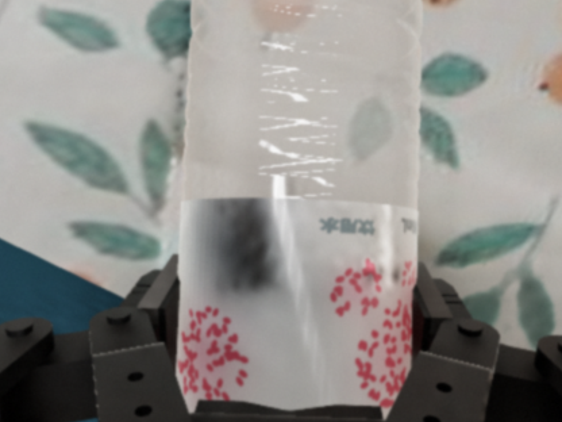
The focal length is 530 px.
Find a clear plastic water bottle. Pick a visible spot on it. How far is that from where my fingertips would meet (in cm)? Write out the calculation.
Where the fingertips would meet: at (296, 292), depth ≈ 15.6 cm
Clear plastic water bottle: at (307, 33), depth ≈ 11.9 cm
Forward = object depth - fingertip depth = 11.9 - 15.6 = -3.7 cm
Right of the fingertips ≈ 0.2 cm
Down from the fingertips ≈ -6.4 cm
Total distance = √(forward² + right² + down²) = √((-3.7)² + 0.2² + (-6.4)²) = 7.4 cm
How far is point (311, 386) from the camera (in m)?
0.114
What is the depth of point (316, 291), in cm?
11.5
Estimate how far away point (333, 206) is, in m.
0.117
